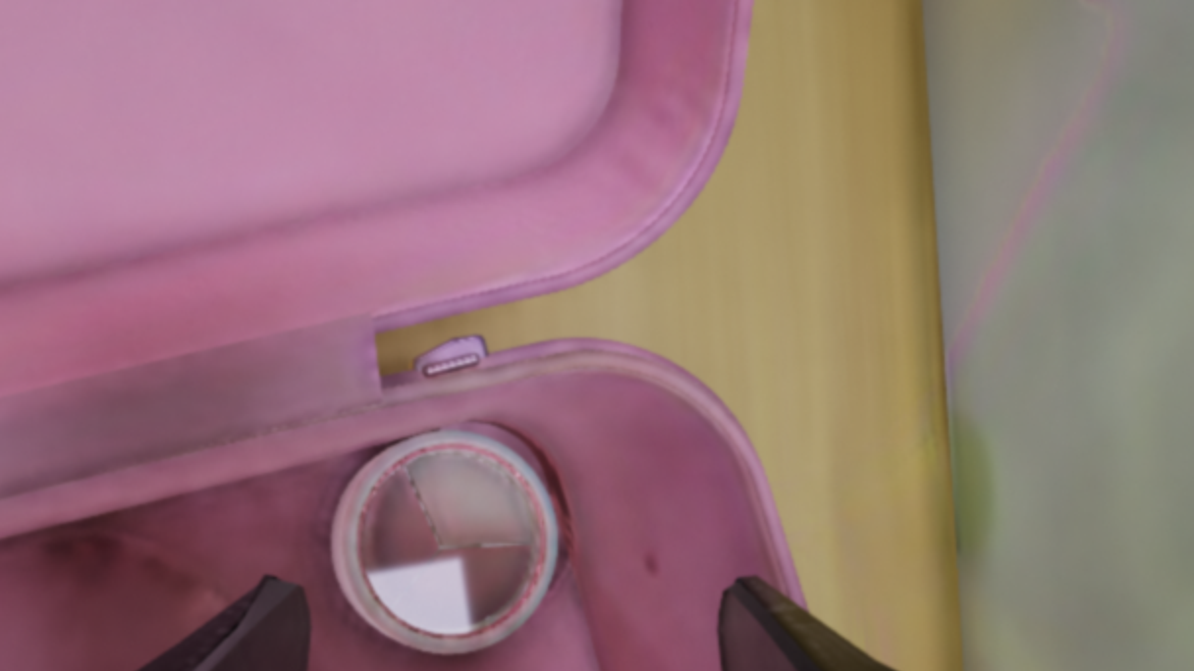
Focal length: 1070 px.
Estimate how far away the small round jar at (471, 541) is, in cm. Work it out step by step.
Real size: about 4.9 cm
Endpoints: (332, 541), (557, 541)
Apparent size = 557 - 332 = 225 px
Depth = focal length * real size / apparent size = 1070 * 4.9 / 225 = 23.3 cm
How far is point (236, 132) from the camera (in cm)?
15.6
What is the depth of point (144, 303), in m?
0.153
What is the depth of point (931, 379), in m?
0.307
